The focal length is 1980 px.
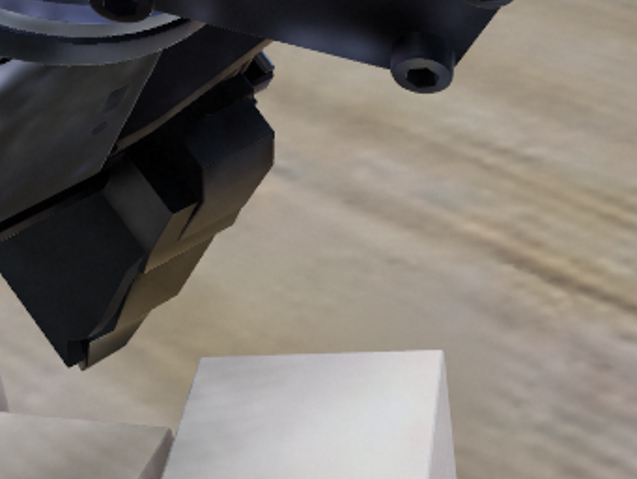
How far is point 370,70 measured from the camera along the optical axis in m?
0.376

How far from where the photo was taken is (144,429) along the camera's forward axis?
0.227 m

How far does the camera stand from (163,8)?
0.147 metres

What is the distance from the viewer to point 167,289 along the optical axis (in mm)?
253

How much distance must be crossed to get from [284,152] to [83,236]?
0.112 m

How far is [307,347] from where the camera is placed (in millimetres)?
294

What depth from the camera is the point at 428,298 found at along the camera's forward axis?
30.2 centimetres

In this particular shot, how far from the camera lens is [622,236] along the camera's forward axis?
311 millimetres

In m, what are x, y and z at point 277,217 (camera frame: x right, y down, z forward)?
(-0.007, -0.004, 0.329)

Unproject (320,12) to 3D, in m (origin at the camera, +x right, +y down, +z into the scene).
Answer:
(0.000, -0.017, 0.147)

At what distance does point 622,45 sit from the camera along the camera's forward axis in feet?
1.222

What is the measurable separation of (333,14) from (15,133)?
45 mm

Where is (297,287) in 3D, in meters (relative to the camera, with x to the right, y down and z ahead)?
(-0.003, 0.007, 0.309)

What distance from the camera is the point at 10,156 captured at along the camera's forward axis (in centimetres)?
18.5

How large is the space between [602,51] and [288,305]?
0.100 m
